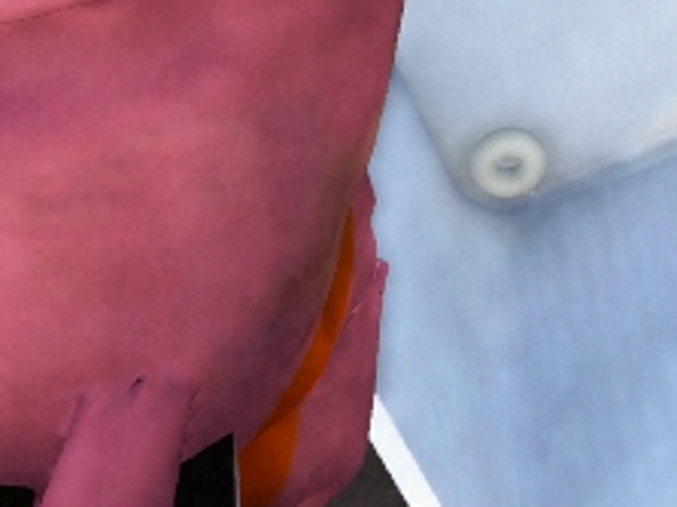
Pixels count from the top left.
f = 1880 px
In the comparison between pixel (168, 119) and pixel (408, 289), the closer to the camera is pixel (168, 119).
Pixel (320, 223) is at a depth of 14.4 centimeters.
Between pixel (59, 110) and pixel (566, 241), the lens is nearest to pixel (59, 110).
The depth of pixel (387, 447) is 38.8 centimeters.
Pixel (210, 350) sits 14.2 centimeters from the camera.
Straight-line distance, pixel (168, 119) to pixel (210, 350): 1.9 centimeters.
